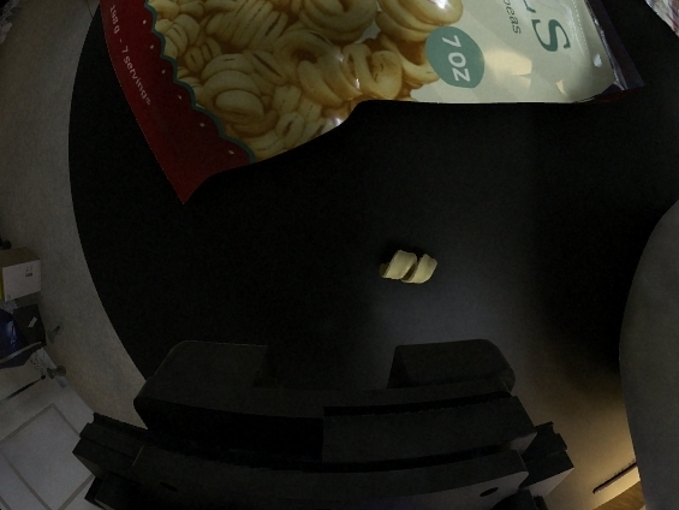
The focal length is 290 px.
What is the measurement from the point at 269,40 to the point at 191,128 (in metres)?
0.061

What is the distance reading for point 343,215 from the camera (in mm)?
152

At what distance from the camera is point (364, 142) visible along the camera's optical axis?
0.144 m

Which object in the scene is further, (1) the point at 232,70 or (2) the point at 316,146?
(2) the point at 316,146

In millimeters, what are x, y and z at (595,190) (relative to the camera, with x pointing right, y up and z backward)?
(161, 41, -131)

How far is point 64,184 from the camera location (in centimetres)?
103.7

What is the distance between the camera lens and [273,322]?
168 millimetres

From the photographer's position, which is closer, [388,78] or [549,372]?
[388,78]

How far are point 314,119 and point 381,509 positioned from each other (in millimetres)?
143

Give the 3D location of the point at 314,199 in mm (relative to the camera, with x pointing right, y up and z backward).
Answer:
(-13, 30, -152)

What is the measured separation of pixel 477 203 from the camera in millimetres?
143

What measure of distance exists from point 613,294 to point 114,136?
0.377 meters

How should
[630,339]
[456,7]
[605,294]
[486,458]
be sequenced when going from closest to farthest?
[486,458], [456,7], [630,339], [605,294]

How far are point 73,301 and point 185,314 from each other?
5.681 feet

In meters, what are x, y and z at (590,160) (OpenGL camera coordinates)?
(0.156, 0.060, -0.128)

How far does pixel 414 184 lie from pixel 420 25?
79mm

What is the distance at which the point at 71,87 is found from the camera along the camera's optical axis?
3.071 ft

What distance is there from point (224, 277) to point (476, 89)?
0.170 meters

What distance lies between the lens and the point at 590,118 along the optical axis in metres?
0.122

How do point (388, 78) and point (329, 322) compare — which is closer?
point (388, 78)

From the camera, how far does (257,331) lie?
0.558 feet

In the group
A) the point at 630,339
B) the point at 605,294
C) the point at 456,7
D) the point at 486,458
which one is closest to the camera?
the point at 486,458

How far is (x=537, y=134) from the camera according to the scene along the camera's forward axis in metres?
0.131
